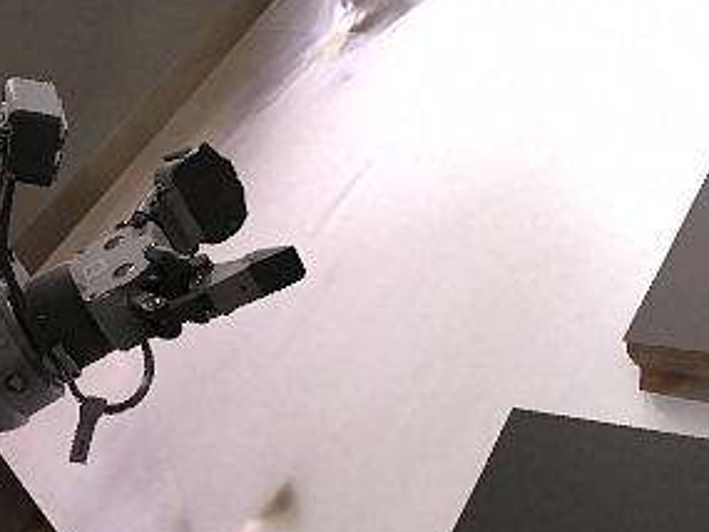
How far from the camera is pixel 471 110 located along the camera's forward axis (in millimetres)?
1128

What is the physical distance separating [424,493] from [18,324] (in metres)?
0.386

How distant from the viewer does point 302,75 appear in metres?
1.512

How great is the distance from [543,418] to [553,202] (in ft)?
1.013

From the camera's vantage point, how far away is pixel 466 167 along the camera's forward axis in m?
1.057

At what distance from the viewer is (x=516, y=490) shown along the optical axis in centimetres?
64.4

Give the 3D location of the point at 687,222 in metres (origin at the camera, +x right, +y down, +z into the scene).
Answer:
(0.255, -0.033, 0.739)

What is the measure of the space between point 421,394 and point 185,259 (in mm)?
402

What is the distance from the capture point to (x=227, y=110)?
161.5 centimetres

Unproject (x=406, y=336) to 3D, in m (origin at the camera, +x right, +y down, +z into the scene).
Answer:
(0.051, 0.068, 0.933)

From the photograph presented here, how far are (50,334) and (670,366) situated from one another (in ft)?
1.378

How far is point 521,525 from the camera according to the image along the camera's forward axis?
623 millimetres

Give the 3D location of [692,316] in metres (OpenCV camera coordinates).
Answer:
(0.238, 0.036, 0.677)

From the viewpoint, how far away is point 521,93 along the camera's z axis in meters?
1.084

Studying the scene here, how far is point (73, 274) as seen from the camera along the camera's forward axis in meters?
0.534

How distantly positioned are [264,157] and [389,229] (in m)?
0.385

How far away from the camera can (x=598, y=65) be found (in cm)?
102.3
